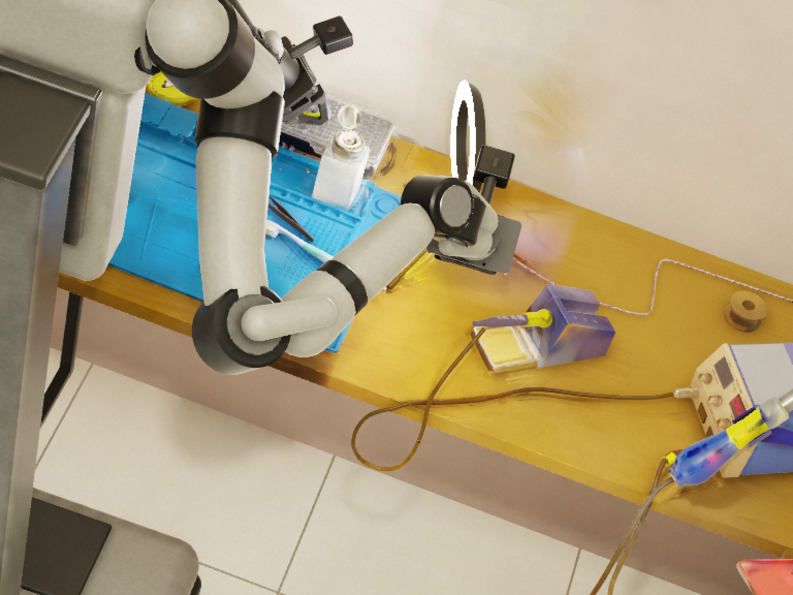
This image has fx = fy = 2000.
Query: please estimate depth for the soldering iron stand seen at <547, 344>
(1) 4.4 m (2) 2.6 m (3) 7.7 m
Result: (2)
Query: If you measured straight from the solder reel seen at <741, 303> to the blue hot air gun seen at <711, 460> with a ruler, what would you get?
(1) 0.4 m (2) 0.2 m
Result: (1)
